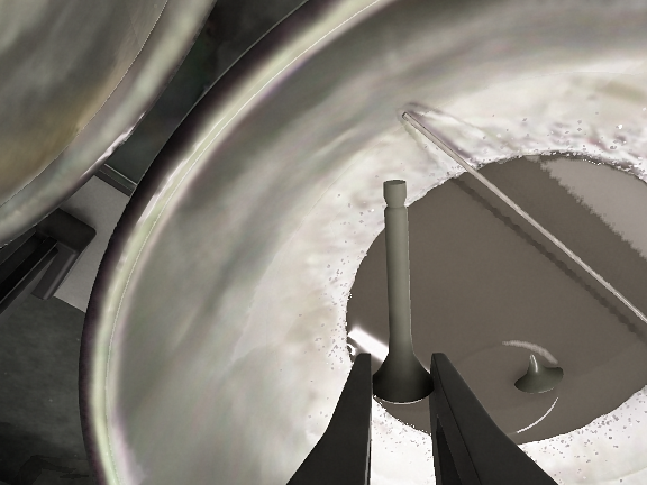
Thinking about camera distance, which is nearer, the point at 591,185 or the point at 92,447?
the point at 92,447

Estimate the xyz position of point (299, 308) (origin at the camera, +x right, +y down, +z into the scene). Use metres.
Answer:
(-0.010, 0.027, 0.227)

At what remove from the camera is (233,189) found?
14.8 centimetres

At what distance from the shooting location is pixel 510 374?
0.836 feet

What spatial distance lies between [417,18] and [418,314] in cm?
14.7

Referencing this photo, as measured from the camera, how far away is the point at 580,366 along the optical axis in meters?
0.254

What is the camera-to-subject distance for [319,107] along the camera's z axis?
14.1 cm

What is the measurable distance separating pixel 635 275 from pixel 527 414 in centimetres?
8.6

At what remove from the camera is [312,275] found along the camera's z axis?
22.1 centimetres

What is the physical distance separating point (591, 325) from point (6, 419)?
5.305 feet

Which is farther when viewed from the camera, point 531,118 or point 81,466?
point 81,466

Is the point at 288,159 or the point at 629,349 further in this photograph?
the point at 629,349

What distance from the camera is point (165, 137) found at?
0.233 meters

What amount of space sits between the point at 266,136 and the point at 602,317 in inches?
7.23

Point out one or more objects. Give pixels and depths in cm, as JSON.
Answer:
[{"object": "valve", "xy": [400, 375], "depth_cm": 12.5}]

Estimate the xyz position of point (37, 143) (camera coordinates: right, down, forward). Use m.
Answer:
(-0.062, -0.022, 0.126)

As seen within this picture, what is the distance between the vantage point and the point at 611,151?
20.2cm

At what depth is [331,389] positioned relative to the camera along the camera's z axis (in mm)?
252
